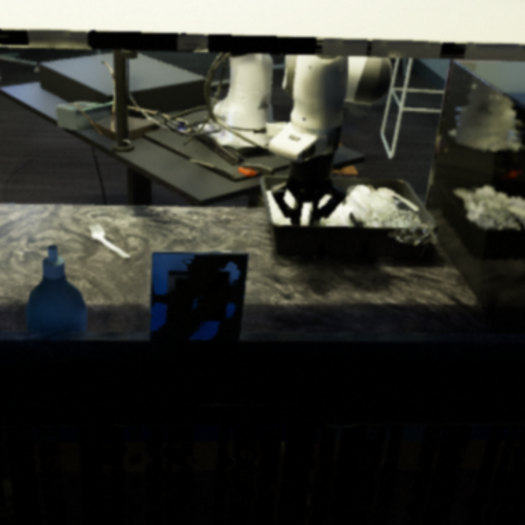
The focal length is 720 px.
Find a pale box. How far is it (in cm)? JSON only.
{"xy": [74, 114], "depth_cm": 209.8}
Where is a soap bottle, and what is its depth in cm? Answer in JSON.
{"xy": [44, 309], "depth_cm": 91.9}
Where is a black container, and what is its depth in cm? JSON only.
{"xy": [369, 247], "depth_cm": 131.9}
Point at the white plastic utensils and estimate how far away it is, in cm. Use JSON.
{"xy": [403, 218], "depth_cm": 130.0}
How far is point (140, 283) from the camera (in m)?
1.226
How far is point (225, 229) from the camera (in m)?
1.424
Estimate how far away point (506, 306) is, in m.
1.093
